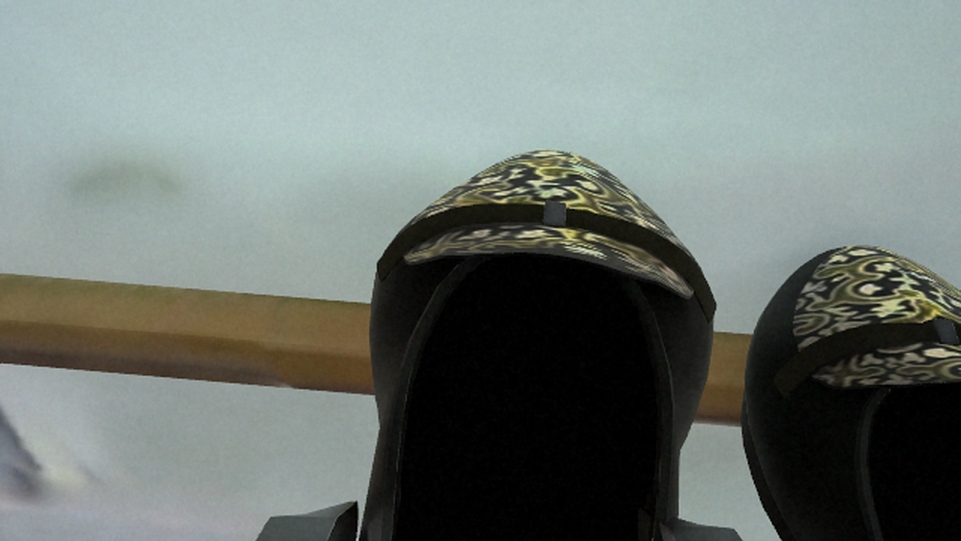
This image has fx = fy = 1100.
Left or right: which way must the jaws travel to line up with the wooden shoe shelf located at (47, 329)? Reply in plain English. The answer is left.
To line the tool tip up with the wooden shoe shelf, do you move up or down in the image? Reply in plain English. Up, in its own frame.
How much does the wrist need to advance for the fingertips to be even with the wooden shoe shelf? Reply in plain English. Something like 15.1 centimeters.
